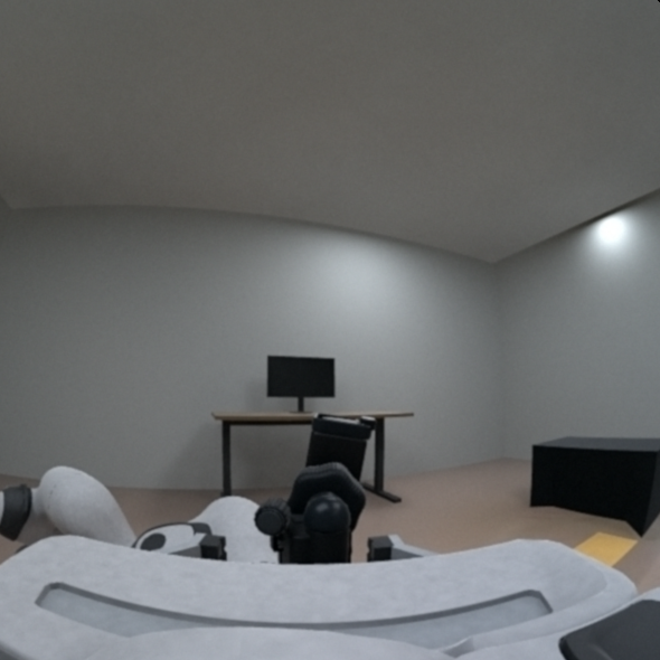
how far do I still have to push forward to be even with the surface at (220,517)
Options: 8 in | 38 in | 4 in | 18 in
8 in
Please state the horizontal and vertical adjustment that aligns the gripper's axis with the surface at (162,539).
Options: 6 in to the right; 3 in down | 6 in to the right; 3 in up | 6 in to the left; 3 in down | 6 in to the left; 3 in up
6 in to the left; 3 in down
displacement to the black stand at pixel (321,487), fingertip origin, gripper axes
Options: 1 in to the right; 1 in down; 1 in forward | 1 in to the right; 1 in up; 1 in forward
1 in to the right; 1 in up; 1 in forward
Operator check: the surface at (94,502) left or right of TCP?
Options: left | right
left
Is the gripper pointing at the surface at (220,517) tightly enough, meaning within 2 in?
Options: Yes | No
No
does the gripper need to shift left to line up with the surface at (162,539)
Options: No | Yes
Yes
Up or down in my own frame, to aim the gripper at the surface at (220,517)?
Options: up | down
down
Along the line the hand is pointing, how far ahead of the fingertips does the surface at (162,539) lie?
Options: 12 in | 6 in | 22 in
6 in
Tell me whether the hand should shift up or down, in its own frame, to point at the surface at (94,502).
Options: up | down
down
